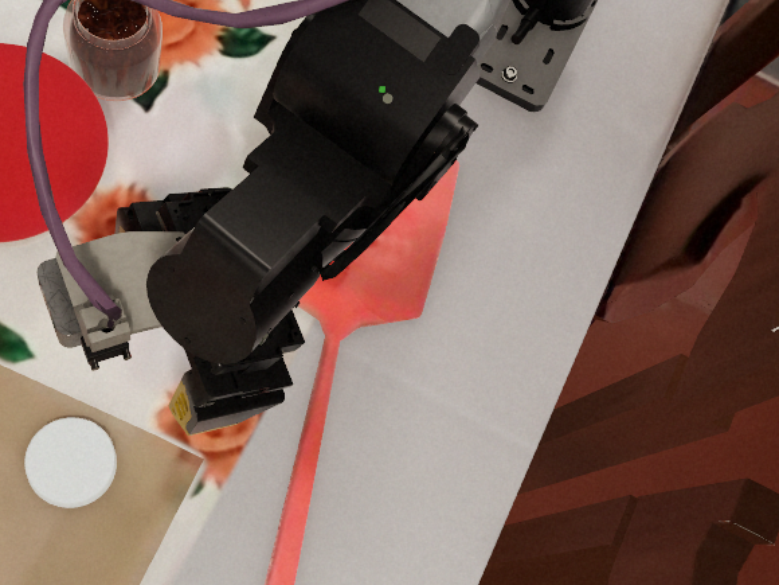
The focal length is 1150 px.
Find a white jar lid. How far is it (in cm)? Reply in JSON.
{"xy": [65, 452], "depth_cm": 72.8}
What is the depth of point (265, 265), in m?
0.468
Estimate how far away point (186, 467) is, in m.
0.750
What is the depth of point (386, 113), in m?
0.482
